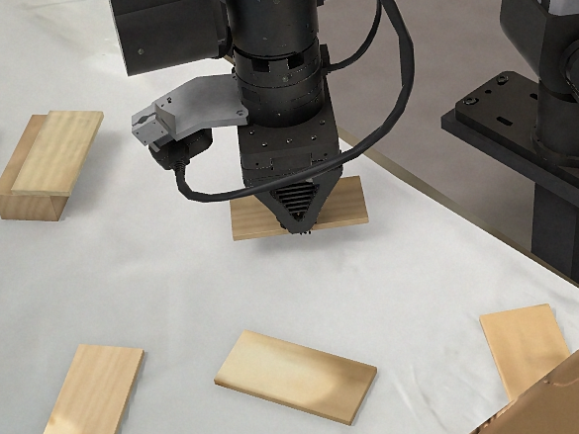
### Next, the distance between the point at (252, 63) and the thin wooden board located at (341, 383).
Options: 0.098 m | 0.215 m | 0.045 m
0.215 m

### Give me the range from the camera to the point at (256, 77).
Options: 1.524 m | 0.346 m | 0.726 m | 0.165 m
0.726 m

### How long would a straight line from the point at (560, 154) to the point at (203, 120) be?
Options: 0.277 m | 0.146 m
0.277 m

